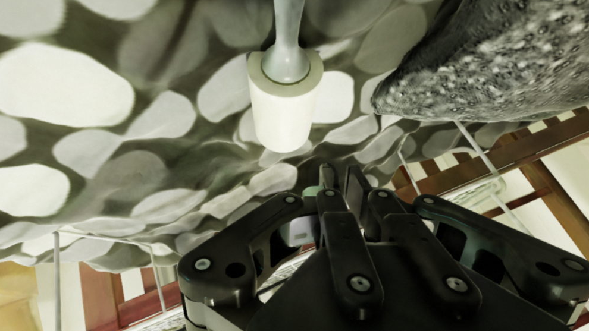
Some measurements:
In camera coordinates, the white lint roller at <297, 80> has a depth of 0.21 m.
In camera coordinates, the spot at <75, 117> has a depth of 0.22 m.
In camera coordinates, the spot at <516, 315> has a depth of 0.07 m.
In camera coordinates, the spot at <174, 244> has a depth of 0.54 m.
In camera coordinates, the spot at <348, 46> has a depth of 0.25 m.
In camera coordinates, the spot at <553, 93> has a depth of 0.25 m.
